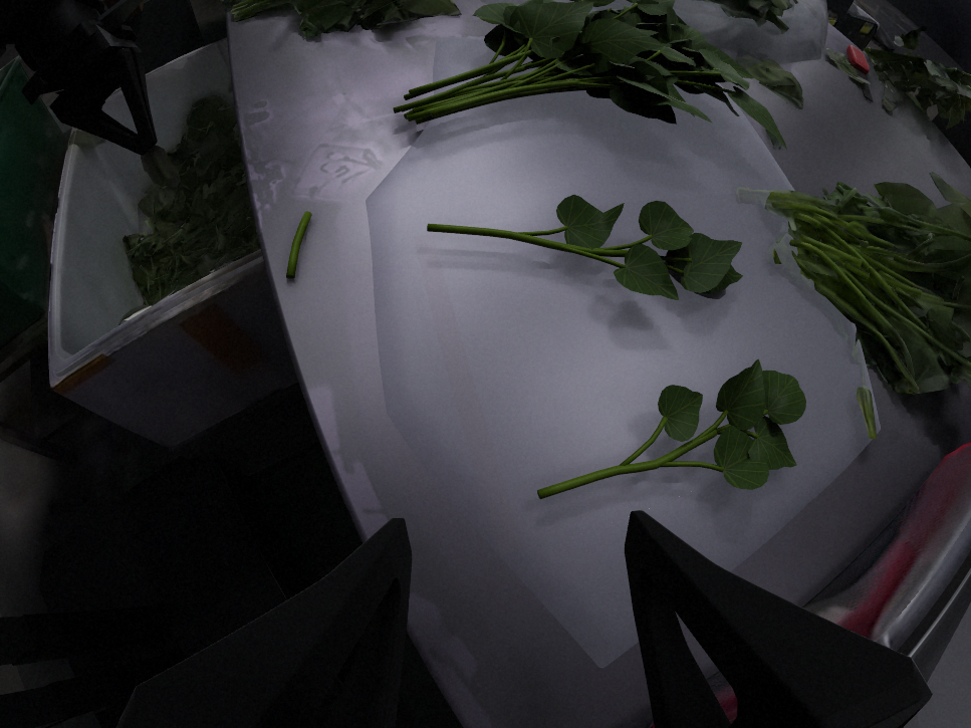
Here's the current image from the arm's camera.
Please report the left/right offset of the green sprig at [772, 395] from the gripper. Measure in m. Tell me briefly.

From here, 0.155 m to the right.

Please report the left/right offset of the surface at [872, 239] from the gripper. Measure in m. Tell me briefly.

From here, 0.315 m to the right.

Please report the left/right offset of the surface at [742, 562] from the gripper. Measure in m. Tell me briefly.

From here, 0.131 m to the right.

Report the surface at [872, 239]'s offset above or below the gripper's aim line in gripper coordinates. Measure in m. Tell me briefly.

It's 0.056 m up.

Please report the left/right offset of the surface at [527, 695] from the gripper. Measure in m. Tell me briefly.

From here, 0.006 m to the right.

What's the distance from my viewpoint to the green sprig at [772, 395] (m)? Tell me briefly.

Looks like 0.245 m.

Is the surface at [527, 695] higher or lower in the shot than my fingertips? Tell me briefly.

In the shot, the surface at [527, 695] appears lower than the fingertips.

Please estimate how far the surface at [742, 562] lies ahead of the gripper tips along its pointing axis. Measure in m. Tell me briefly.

Something like 0.078 m.

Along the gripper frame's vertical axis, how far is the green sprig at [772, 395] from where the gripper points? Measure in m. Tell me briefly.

The gripper should go 0.034 m down.

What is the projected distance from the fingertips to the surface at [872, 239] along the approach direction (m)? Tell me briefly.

Approx. 0.238 m.

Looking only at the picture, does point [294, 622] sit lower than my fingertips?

Yes.

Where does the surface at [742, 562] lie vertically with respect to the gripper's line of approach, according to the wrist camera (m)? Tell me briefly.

Just 0.114 m down.

